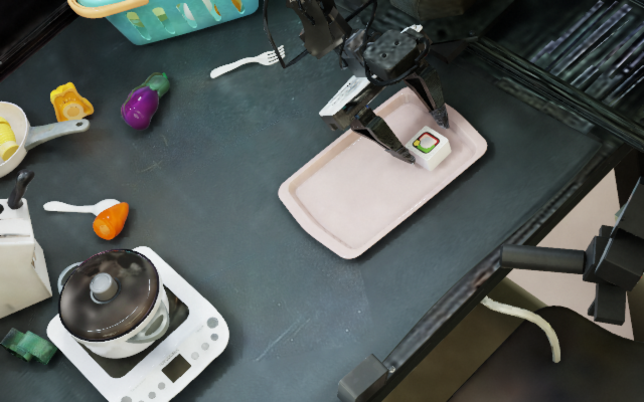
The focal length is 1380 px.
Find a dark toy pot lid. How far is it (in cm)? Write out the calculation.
Location: (114, 278)
Endpoints: (70, 333), (146, 257)
Span in pixels = sqrt((146 - 70)**2 + (333 - 257)**2) = 107 px
Physical span ~ 11.6 cm
Distance from the camera = focal length * physical span / span in pixels = 1380 * 11.6 / 107 = 149.6 cm
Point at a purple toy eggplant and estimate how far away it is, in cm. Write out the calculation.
Location: (140, 109)
Endpoints: (131, 91), (157, 105)
Span in pixels = sqrt((157 - 131)**2 + (105 - 91)**2) = 30 px
Physical span ~ 3.7 cm
Distance from the camera = focal length * physical span / span in pixels = 1380 * 3.7 / 30 = 170.2 cm
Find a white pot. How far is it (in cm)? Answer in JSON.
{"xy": [146, 334], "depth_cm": 146.4}
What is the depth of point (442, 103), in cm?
158.1
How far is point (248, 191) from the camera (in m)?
1.65
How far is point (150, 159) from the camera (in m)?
1.72
